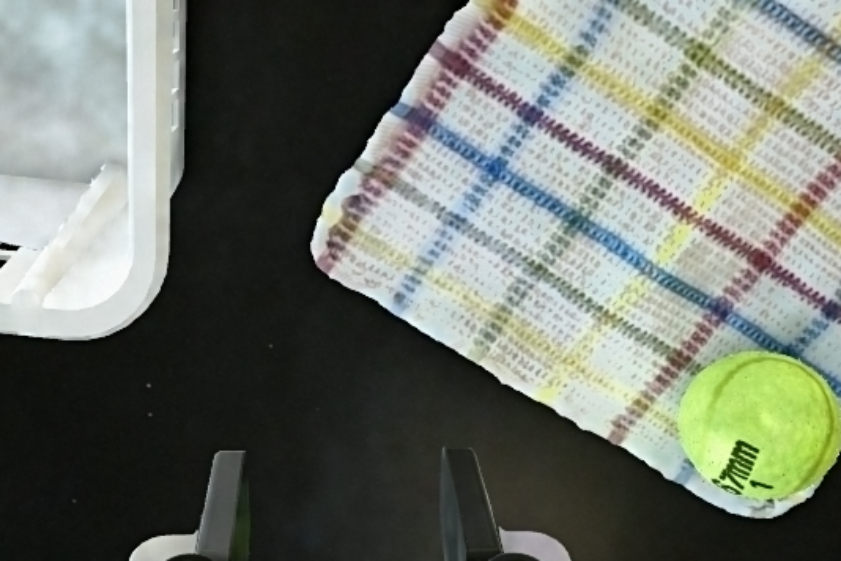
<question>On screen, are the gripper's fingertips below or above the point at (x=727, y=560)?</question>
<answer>The gripper's fingertips appear above the point at (x=727, y=560) in the photo.</answer>
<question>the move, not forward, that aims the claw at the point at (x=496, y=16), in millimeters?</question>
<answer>Go 65 millimetres right and 83 millimetres up.</answer>
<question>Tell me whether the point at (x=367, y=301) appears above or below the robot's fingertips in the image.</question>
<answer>The point at (x=367, y=301) appears above the robot's fingertips in the image.</answer>
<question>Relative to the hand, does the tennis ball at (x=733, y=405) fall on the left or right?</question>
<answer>right</answer>
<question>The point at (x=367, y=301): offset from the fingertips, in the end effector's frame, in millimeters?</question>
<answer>In the tool frame, the offset from the fingertips to the point at (x=367, y=301) is 16 millimetres right, 47 millimetres down and 219 millimetres forward.</answer>
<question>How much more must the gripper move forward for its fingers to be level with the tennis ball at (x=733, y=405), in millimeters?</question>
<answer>157 millimetres along the approach axis.</answer>
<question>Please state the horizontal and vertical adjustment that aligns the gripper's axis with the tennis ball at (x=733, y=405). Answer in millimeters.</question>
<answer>To line the gripper up with the tennis ball at (x=733, y=405) in its own frame, it should move 170 millimetres right and 69 millimetres down.</answer>
